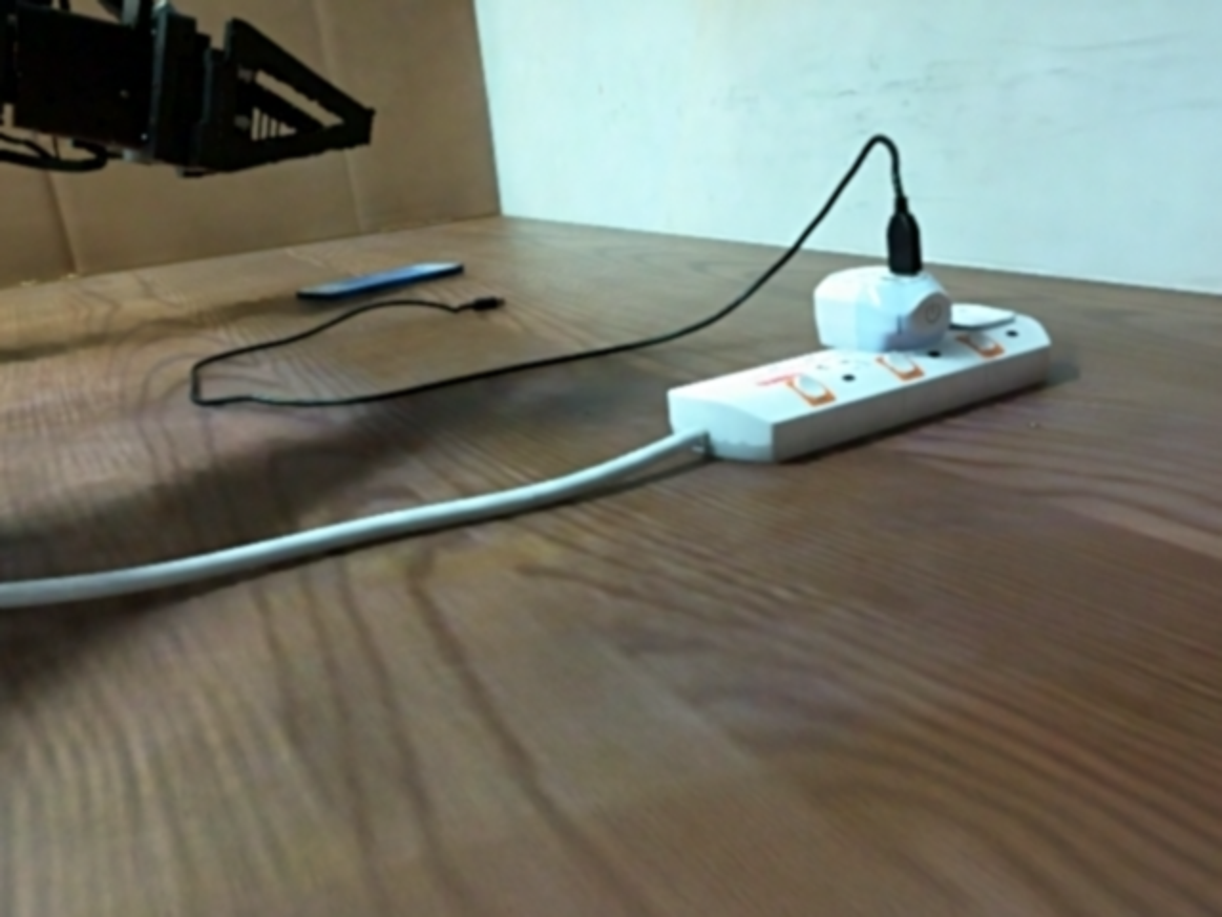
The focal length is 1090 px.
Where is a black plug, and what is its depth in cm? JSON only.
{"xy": [911, 251], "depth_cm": 52.2}
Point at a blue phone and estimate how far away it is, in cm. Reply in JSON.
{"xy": [333, 291], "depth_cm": 102.4}
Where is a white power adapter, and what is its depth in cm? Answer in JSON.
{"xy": [850, 321], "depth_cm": 53.4}
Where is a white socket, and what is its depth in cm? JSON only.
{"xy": [829, 394], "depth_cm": 48.5}
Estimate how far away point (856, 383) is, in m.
0.496
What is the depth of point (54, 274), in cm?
141.5
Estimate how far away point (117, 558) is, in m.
0.443
